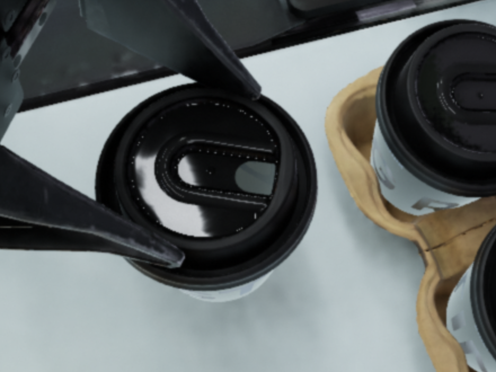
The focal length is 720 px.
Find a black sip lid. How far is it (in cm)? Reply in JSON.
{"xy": [198, 192], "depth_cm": 28.0}
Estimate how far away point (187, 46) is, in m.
0.274
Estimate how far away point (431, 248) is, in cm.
38.7
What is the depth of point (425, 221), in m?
0.395
